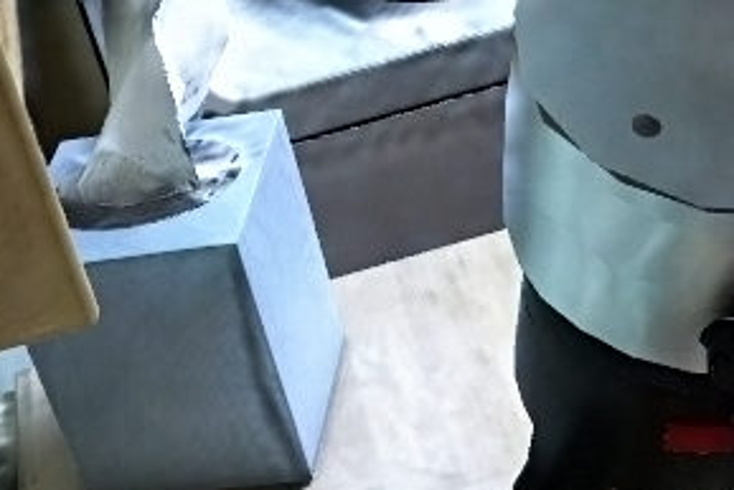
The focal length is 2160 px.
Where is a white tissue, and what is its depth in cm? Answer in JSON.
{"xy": [161, 19], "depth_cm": 97.4}
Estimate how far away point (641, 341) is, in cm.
42.0
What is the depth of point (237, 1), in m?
1.400
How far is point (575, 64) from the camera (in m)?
0.387
